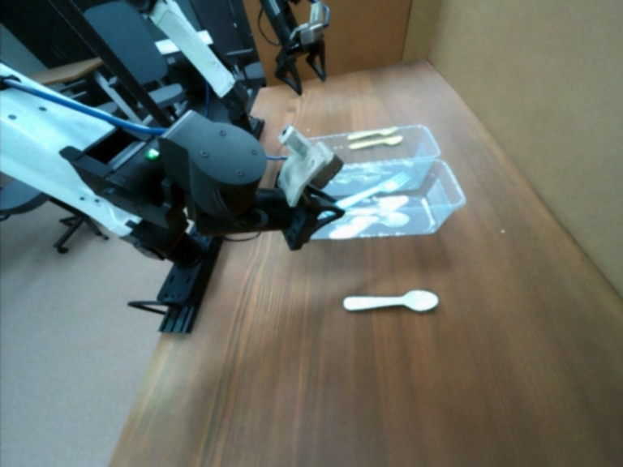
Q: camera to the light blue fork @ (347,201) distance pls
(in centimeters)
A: 31.3 cm
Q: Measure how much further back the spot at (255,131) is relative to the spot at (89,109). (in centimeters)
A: 55.7 cm
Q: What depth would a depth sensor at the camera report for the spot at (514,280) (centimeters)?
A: 34.2 cm
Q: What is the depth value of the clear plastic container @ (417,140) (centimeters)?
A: 49.4 cm
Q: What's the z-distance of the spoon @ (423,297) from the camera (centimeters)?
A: 34.4 cm
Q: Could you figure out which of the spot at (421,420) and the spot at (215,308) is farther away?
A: the spot at (215,308)
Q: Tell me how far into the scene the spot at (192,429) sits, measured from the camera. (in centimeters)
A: 29.8 cm
